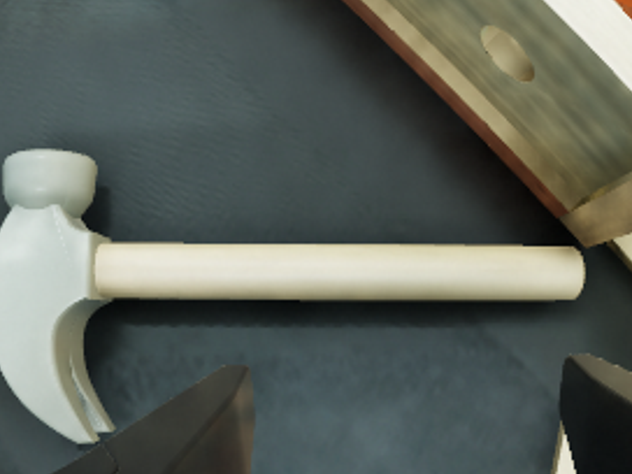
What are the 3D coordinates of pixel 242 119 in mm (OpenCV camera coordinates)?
(-21, -33, 195)

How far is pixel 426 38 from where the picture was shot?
0.600 feet

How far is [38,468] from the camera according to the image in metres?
0.185

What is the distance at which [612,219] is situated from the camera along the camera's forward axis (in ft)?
0.514

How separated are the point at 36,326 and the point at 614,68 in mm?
142

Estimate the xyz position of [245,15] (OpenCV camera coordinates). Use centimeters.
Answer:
(-2.1, -6.5, 19.8)

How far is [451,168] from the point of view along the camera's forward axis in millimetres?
192

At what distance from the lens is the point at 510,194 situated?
19.1 centimetres

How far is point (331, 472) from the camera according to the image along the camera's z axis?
0.183m

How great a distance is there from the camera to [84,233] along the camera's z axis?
169mm

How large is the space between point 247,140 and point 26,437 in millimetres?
107

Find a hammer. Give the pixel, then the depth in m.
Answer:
[73,277], 0.166 m

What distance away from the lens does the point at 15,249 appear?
0.168 meters

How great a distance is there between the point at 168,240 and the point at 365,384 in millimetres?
67

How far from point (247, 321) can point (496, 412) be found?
0.073 m
